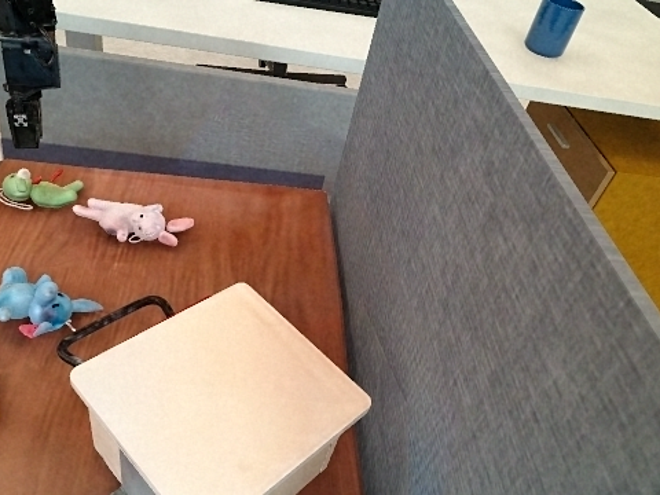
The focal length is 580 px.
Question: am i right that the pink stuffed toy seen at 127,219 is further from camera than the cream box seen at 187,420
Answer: yes

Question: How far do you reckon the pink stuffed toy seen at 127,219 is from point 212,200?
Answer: ~0.120m

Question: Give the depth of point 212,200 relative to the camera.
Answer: That's 0.704m.

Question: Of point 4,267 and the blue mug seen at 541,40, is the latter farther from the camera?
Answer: yes

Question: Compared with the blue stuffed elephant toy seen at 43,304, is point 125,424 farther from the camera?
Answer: no

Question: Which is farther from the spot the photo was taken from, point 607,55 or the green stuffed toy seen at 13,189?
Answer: Farther: point 607,55

